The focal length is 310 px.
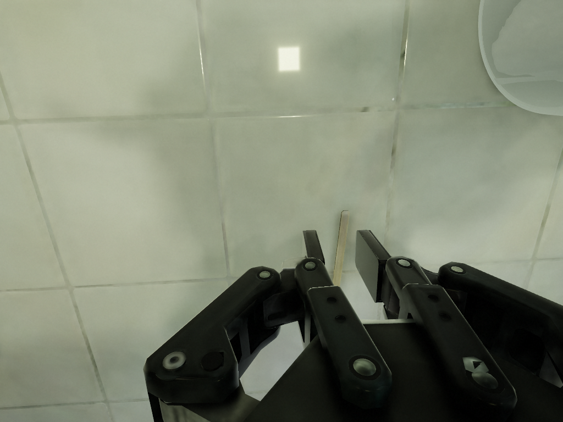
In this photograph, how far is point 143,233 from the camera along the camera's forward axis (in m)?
0.206

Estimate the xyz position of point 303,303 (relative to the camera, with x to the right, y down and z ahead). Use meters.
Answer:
(0.009, 0.037, 0.123)

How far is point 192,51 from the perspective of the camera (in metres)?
0.170

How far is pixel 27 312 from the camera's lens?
0.223 meters

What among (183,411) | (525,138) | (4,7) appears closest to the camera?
(183,411)

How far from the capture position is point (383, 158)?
0.645ft

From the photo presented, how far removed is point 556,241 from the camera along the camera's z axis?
224 mm

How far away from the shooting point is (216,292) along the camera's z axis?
0.225 m

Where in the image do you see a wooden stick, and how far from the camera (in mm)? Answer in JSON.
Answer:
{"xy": [340, 240], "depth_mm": 212}

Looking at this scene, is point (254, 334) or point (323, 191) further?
point (323, 191)

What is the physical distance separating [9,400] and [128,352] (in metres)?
0.111

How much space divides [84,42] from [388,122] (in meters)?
0.175

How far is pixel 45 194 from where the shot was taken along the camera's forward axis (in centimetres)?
19.4

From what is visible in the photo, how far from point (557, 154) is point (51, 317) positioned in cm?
36.3

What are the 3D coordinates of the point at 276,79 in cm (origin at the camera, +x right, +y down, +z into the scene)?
(-0.3, -7.5, 17.7)

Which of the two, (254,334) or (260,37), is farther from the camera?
(260,37)

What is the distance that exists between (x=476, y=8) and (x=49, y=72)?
23.5 centimetres

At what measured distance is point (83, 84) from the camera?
0.173m
